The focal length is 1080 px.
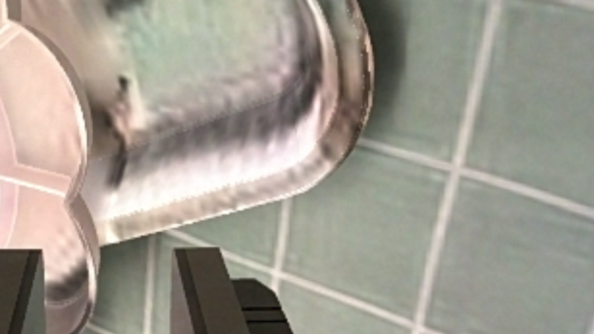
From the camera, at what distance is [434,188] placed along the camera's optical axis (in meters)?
0.254

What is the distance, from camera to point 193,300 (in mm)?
137

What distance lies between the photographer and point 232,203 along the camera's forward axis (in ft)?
0.850

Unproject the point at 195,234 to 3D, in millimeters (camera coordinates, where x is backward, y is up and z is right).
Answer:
(-292, -18, -27)

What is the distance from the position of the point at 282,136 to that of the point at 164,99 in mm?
38

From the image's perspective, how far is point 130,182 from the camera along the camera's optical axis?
0.280 metres

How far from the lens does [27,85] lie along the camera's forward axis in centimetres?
27.6

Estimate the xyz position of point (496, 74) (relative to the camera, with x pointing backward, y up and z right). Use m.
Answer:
(-0.235, 0.019, 0.041)

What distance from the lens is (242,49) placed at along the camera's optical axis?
0.844 feet

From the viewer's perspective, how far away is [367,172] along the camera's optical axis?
10.23 inches

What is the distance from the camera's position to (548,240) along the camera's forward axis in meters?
0.248

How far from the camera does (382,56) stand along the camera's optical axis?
24.4cm

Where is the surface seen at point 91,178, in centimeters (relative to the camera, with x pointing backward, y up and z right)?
(-29.1, -0.3, -5.6)
